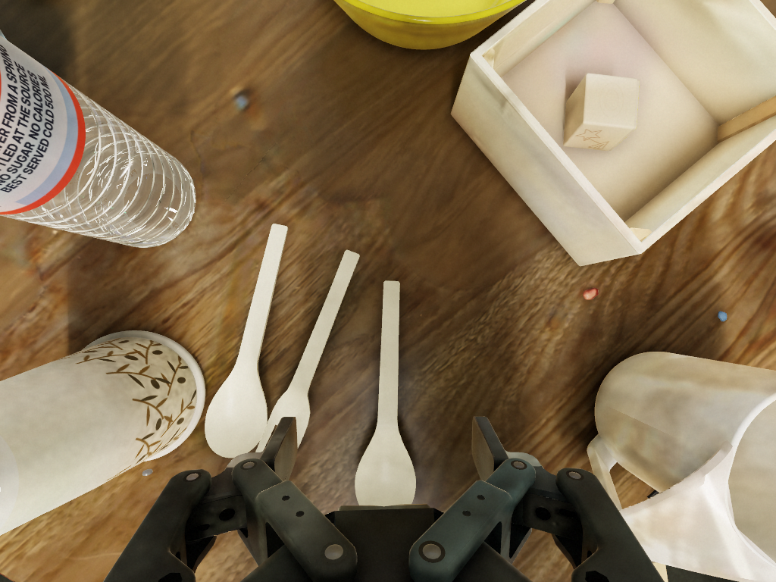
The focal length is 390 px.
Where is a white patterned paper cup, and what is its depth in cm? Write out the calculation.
Pixel: (103, 410)
Edge pixels: (55, 360), (112, 478)
Size in the image = sqrt((112 - 55)^2 + (478 - 360)^2) = 131 px
Real size ≈ 6.5 cm
Depth = focal length * real size / size in the image = 390 * 6.5 / 131 = 19.4 cm
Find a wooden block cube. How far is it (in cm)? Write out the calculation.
Pixel: (596, 115)
Edge pixels: (597, 150), (605, 75)
Size in the image = sqrt((605 - 597)^2 + (150 - 75)^2) = 75 px
Real size ≈ 4.3 cm
Depth = focal length * real size / size in the image = 390 * 4.3 / 75 = 22.4 cm
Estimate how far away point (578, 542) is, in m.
0.137
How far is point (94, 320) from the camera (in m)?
0.253
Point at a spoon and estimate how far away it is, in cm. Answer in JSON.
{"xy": [244, 408], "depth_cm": 24.9}
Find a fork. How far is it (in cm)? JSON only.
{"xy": [290, 402], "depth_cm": 24.6}
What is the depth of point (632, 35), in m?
0.255
